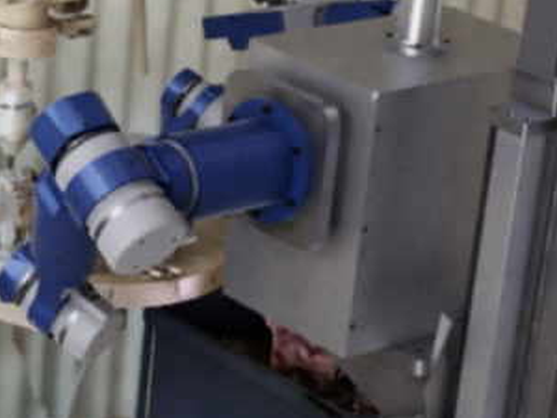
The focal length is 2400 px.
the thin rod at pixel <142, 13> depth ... 297 cm.
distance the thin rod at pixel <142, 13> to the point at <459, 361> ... 88 cm.
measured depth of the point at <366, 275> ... 225 cm.
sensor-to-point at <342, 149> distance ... 222 cm.
